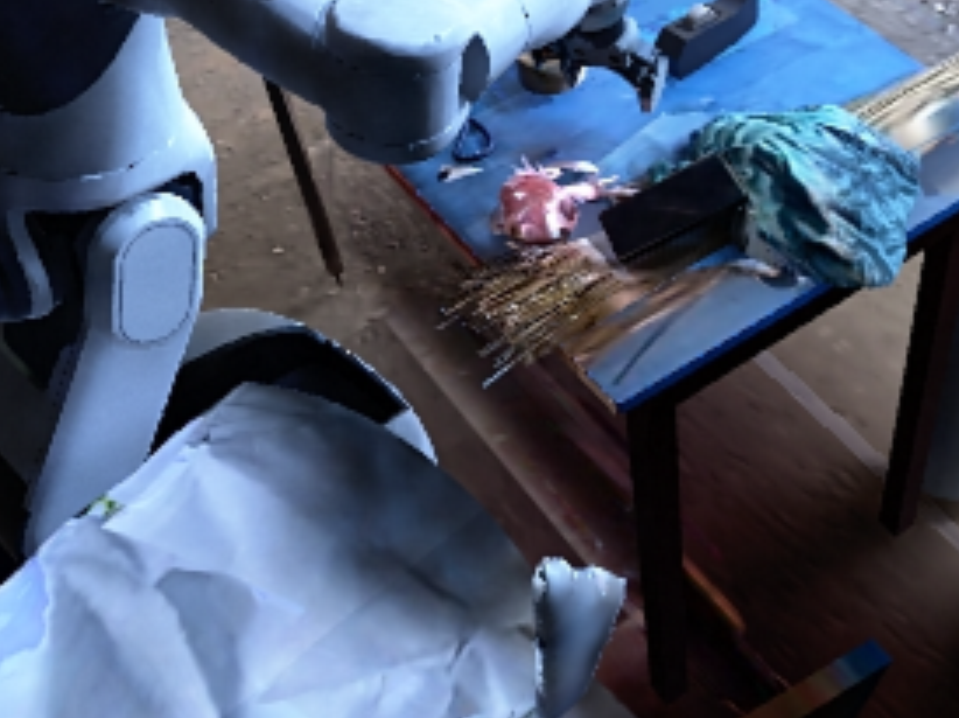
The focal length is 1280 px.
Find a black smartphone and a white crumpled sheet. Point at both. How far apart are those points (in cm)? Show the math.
Black smartphone: at (656, 218), depth ≈ 136.4 cm
White crumpled sheet: at (218, 695), depth ≈ 130.1 cm
Offset in the image plane ≈ 66.1 cm
Depth offset = 136.4 - 130.1 = 6.3 cm
Total distance = sqrt(offset in the image plane^2 + depth offset^2) = sqrt(66.1^2 + 6.3^2) = 66.4 cm
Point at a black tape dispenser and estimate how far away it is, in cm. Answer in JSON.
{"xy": [694, 40], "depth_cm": 155.8}
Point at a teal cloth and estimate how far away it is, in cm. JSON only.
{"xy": [827, 211], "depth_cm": 134.6}
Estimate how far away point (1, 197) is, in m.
1.339
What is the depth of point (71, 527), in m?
1.469
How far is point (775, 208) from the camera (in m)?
1.346
